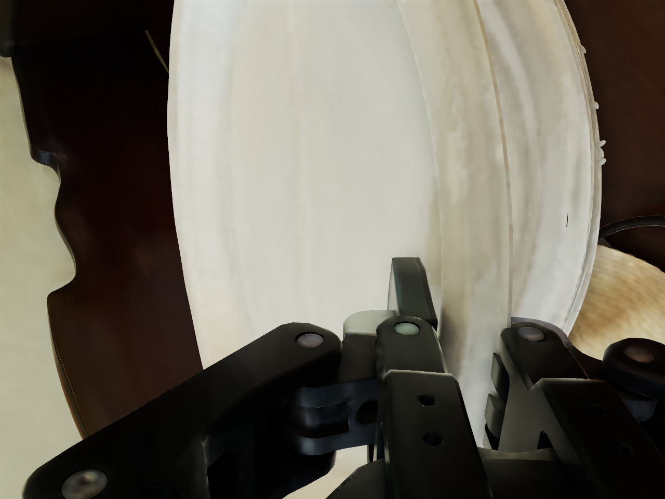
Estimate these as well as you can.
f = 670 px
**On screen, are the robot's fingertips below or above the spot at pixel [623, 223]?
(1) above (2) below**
(2)

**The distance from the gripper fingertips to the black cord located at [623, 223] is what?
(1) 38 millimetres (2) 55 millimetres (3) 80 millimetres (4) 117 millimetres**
(4)

